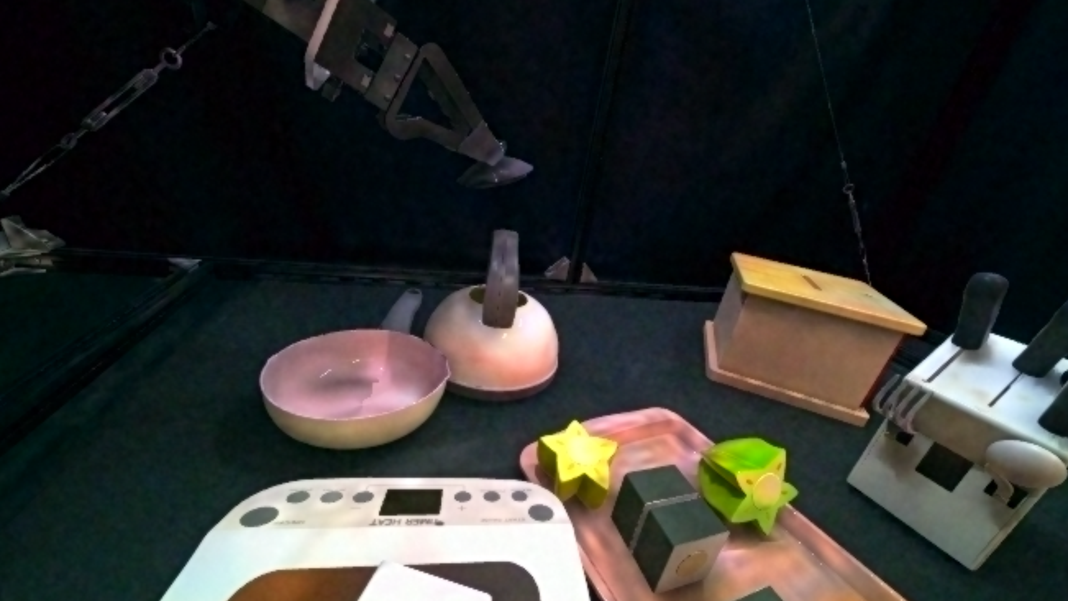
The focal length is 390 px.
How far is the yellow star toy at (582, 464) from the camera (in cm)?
23.3
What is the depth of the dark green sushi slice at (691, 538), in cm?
20.7
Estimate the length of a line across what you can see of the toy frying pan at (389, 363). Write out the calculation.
Physical size ≈ 11.8 cm
Opposite edges: (275, 424), (437, 348)
Size in pixels = √((437 - 275)² + (424 - 348)²) = 179 px
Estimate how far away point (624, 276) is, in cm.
61.6
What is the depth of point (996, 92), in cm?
59.8
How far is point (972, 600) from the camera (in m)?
0.227
